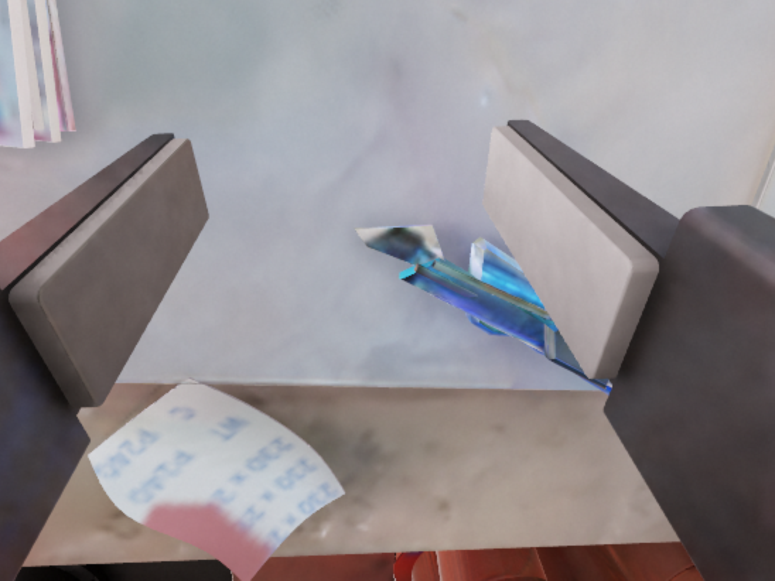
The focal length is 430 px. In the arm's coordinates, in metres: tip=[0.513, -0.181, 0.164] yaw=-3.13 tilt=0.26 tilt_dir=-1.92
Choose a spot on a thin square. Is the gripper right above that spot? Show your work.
Thin square: at (14, 75)
Going straight down, the gripper lands at: (329, 145)
Error right in the image: about -0.080 m
Error up in the image: about 0.023 m
Image right, in the arm's axes = (cos(yaw), sin(yaw)) = (cos(-3.13), sin(-3.13)) = (-1.000, -0.012)
Image up, in the arm's axes = (-sin(yaw), cos(yaw)) = (0.012, -1.000)
Move = error right * image right + error up * image up = -0.080 * (-1.000, -0.012) + 0.023 * (0.012, -1.000) = (0.080, -0.022) m
New position = tip + move = (0.513, -0.181) + (0.080, -0.022) = (0.593, -0.203) m
Length of the move = sqrt(0.080^2 + (-0.022)^2) = 0.083 m
Lined up (within 0.02 m)? 0.083 >= 0.02, so no
